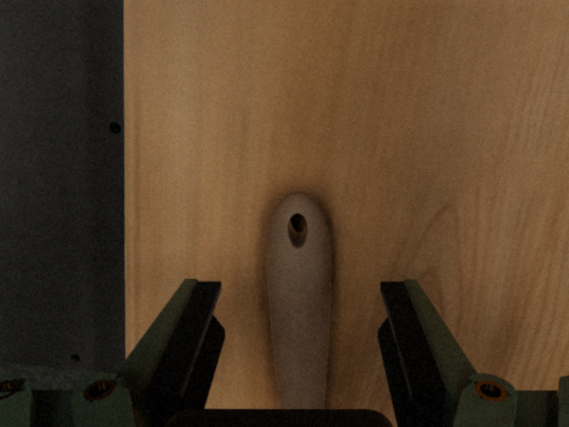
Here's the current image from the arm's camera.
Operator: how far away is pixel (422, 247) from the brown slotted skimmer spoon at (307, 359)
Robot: ~6.3 cm
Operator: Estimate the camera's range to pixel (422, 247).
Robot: The camera is 18.2 cm from pixel (422, 247).
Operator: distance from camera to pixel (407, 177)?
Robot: It's 17.2 cm away.
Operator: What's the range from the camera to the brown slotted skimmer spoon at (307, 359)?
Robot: 18.1 cm, roughly.
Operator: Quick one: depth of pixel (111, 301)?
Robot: That's 47.5 cm.
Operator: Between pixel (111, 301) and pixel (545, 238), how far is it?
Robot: About 41.5 cm.
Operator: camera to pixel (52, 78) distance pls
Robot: It's 40.3 cm away.
